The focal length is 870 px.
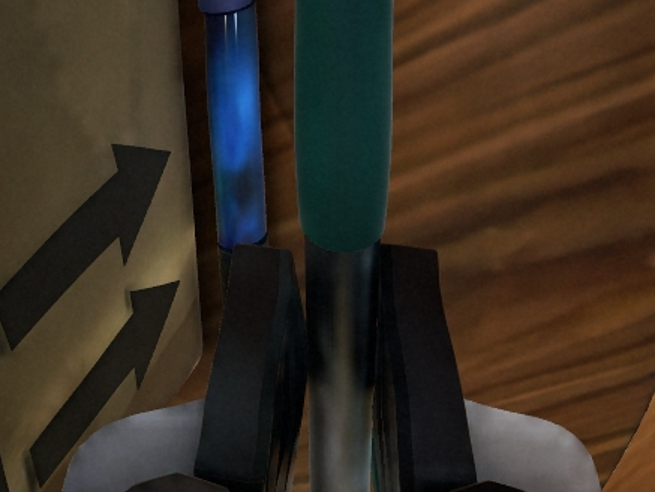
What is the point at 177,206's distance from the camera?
195 mm

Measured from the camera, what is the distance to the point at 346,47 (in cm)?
8.2

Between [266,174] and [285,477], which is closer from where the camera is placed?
[285,477]

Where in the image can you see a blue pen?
(239, 32)

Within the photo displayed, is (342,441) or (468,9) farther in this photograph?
(468,9)

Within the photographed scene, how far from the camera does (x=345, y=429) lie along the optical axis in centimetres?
11.5

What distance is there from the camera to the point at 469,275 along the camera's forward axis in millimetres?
194

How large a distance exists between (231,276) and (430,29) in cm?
8.7

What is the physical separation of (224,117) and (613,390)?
0.11 meters

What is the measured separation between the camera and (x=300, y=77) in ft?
0.28

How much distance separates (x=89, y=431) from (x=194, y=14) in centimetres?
8.8

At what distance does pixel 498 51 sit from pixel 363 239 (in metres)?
0.08

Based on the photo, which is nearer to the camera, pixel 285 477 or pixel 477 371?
pixel 285 477

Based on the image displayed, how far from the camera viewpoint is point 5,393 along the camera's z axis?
0.466 feet

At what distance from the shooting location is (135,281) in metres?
0.18

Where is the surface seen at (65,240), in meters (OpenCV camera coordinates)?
(-0.045, -0.001, 0.151)

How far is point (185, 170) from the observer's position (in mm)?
196

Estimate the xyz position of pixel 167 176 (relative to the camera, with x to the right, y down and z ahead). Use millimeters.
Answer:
(-34, -15, 187)
